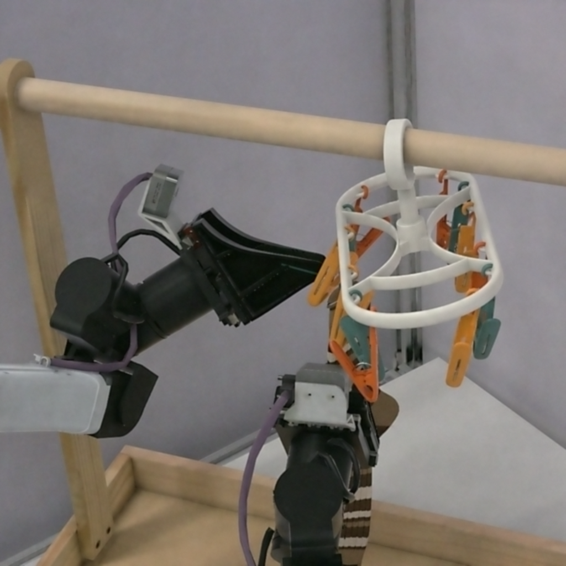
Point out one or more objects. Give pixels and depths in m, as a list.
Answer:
- white clip hanger (354, 323): 1.298 m
- wooden rack (43, 273): 1.533 m

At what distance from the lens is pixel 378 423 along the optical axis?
158.5 cm

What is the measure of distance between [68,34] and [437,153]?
456mm

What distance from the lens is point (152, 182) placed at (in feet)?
4.772

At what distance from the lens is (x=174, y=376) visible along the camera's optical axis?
187.0 cm

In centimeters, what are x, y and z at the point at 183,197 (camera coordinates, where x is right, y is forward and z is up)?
(-10.7, 176.0, 9.2)

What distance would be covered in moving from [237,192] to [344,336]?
47.4cm

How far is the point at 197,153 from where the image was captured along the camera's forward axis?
1746mm

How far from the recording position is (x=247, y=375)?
194.1 centimetres

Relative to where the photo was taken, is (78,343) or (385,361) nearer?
(78,343)

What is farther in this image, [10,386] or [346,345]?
[346,345]

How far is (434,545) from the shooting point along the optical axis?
1.711 m

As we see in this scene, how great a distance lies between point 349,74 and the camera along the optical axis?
1829mm

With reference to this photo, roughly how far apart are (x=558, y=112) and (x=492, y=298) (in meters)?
0.435

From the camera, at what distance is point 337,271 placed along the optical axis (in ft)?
4.759

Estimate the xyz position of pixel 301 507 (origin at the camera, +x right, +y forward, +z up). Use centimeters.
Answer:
(1.5, 133.3, -18.2)

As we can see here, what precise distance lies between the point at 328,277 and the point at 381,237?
0.556 m

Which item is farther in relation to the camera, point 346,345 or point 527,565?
point 527,565
